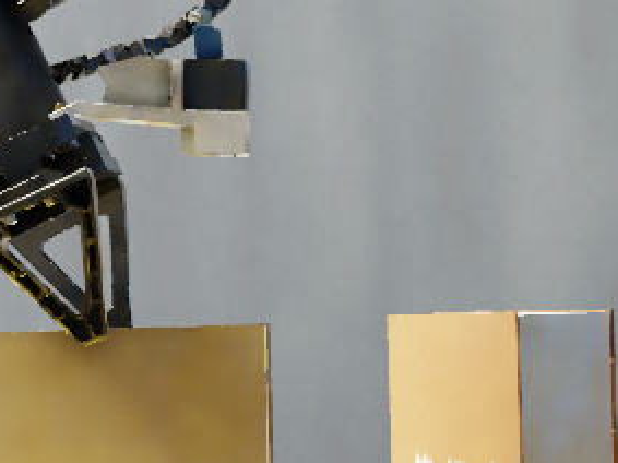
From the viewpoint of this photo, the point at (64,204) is 1.24 m away.
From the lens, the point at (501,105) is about 2.28 m away.
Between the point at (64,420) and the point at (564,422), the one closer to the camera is the point at (564,422).
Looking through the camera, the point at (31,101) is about 1.29 m away.
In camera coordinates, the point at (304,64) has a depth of 2.50 m.
